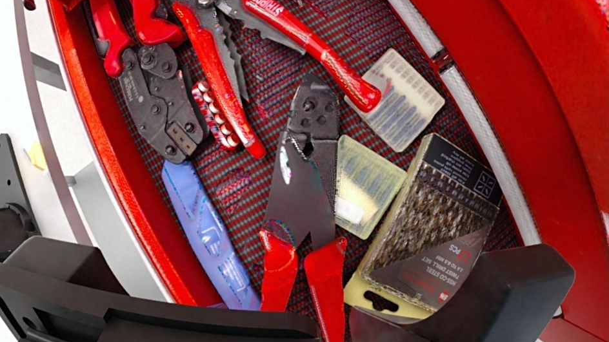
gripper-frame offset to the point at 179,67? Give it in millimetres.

In the end effector's own frame, reaching the point at 179,67 takes a move of 79 millimetres left, 107 millimetres up and 107 millimetres forward.

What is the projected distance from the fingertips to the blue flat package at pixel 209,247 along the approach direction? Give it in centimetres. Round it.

Roughly 6 centimetres ahead of the tips.

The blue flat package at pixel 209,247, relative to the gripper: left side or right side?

Should be left.

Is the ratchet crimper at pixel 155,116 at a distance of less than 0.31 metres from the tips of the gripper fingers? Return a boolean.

True

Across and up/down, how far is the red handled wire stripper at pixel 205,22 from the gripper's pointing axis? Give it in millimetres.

Move the gripper 61 millimetres left and 137 millimetres up.

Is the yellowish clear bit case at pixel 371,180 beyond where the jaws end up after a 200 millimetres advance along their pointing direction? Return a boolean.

False

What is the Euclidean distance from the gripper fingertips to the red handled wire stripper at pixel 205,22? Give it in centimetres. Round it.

Around 19 centimetres, I'd say.

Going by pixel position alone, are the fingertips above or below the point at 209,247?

The fingertips appear below the point at 209,247 in the image.

